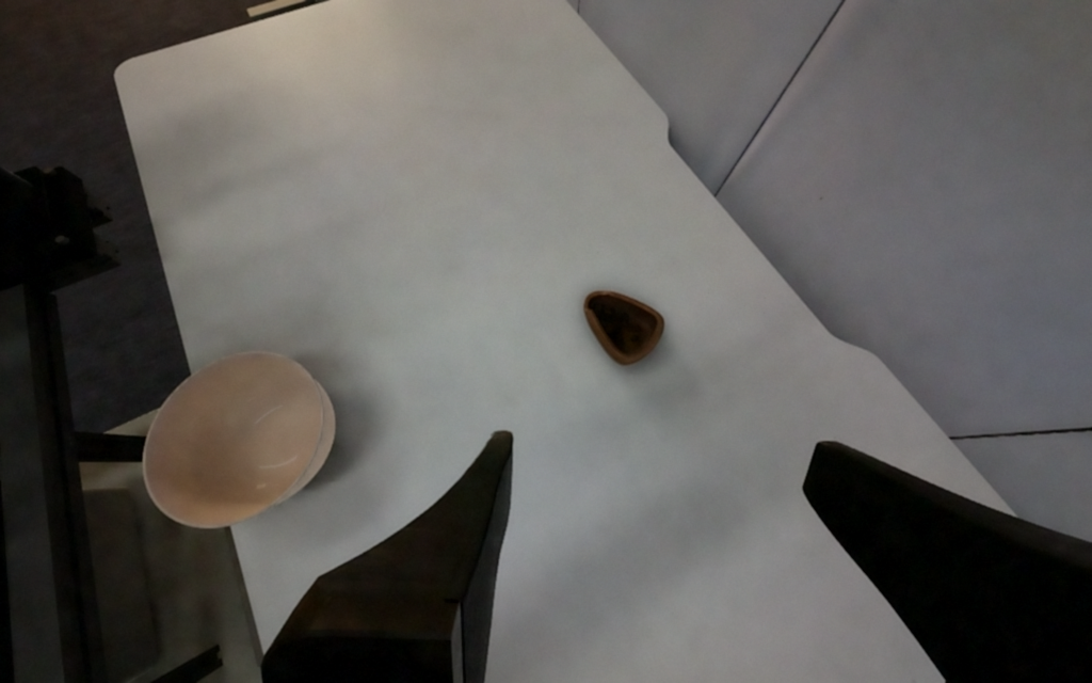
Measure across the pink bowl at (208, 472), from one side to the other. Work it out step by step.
True size ≈ 14.1 cm
Opposite edges: (191, 374), (277, 503)
Size in the image = √((277 − 191)² + (503 − 374)²) = 155 px
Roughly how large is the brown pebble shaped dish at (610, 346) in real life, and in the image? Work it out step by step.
True size ≈ 8.9 cm
Opposite edges: (583, 310), (655, 346)
Size in the image = √((655 − 583)² + (346 − 310)²) = 80 px
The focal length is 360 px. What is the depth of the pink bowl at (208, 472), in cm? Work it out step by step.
Depth = focal length × true size / size in the image = 360 × 14.1 / 155 = 32.7 cm
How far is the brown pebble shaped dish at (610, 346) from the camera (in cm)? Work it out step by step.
Depth = focal length × true size / size in the image = 360 × 8.9 / 80 = 40.0 cm
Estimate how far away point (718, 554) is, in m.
0.353
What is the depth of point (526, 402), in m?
0.396
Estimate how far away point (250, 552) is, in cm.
34.3
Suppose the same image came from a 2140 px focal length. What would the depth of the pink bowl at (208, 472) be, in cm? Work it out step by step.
Depth = focal length × true size / size in the image = 2140 × 14.1 / 155 = 194.7 cm
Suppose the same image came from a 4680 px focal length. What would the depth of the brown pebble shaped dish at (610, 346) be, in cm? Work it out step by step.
Depth = focal length × true size / size in the image = 4680 × 8.9 / 80 = 520.6 cm
